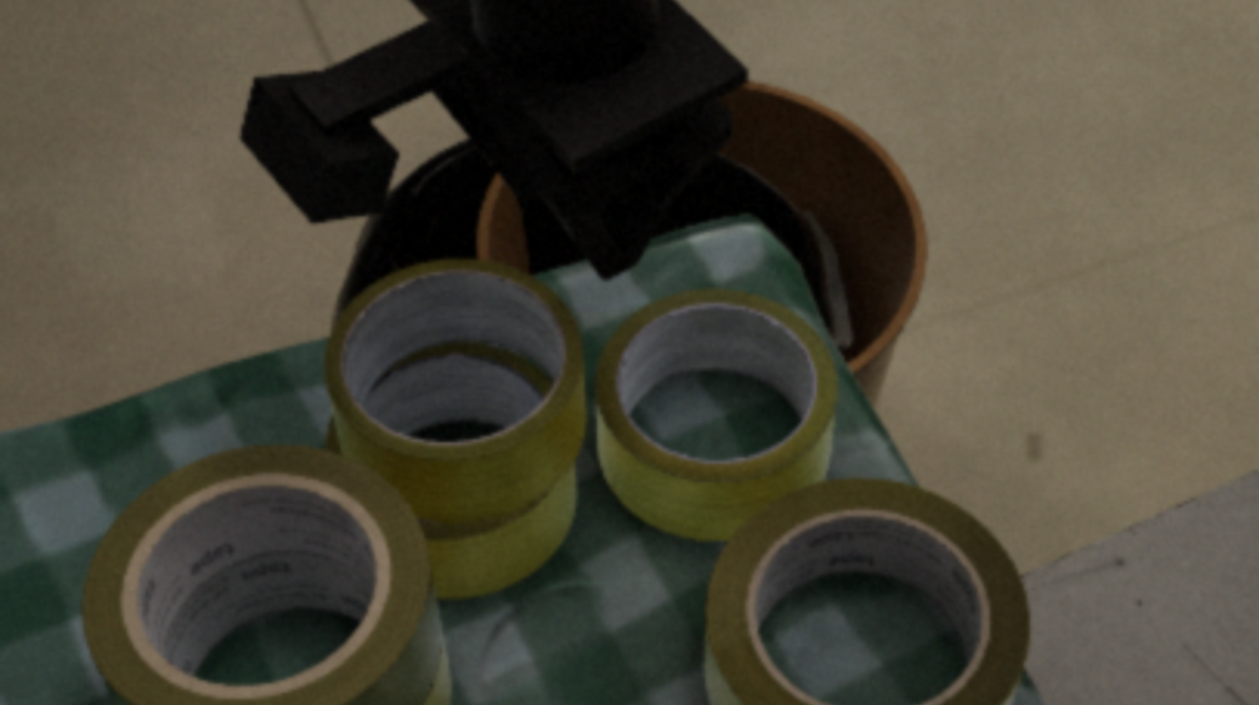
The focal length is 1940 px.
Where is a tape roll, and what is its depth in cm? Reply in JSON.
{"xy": [644, 341], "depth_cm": 75.6}
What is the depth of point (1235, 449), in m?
1.332
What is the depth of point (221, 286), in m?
1.371
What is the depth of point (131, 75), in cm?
148.9
